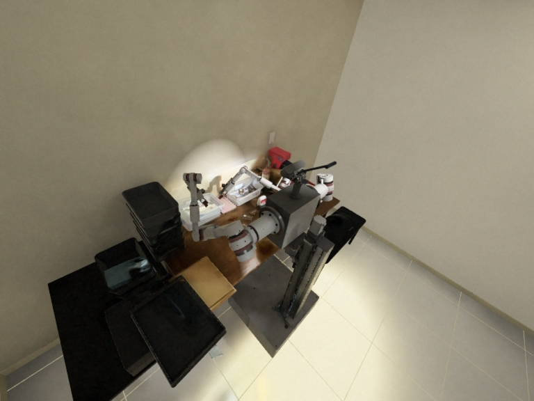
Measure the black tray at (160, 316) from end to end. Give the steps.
Physical span ≈ 44.8 cm
Endpoints: (153, 293), (200, 360)
Span in pixels = √((200 − 153)² + (360 − 293)²) = 82 px
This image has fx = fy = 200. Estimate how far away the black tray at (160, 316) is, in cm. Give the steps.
Depth = focal length × physical span / span in pixels = 200 × 44.8 / 82 = 109.3 cm
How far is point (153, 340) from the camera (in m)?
1.01
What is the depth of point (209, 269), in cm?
135.2
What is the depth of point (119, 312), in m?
1.09
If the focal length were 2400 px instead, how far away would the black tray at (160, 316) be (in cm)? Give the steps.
Depth = focal length × physical span / span in pixels = 2400 × 44.8 / 82 = 1311.2 cm
